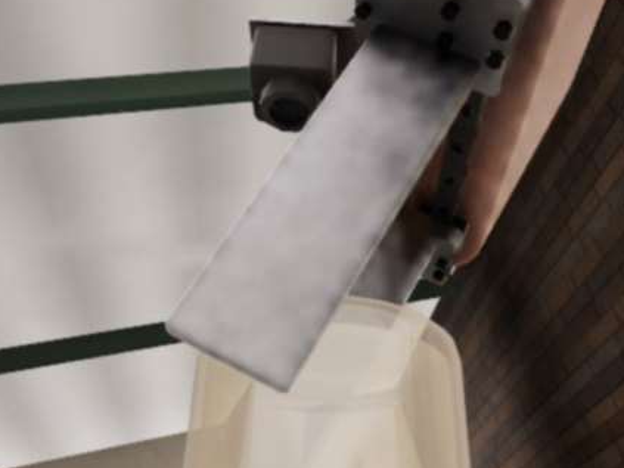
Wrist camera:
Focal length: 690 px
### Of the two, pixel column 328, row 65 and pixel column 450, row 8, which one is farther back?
pixel column 328, row 65

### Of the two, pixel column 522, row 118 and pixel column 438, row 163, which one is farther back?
pixel column 438, row 163

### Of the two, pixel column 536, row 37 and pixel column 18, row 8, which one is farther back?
pixel column 18, row 8

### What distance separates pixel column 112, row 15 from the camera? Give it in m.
about 1.913 m

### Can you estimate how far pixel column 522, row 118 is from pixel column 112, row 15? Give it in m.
about 1.909 m

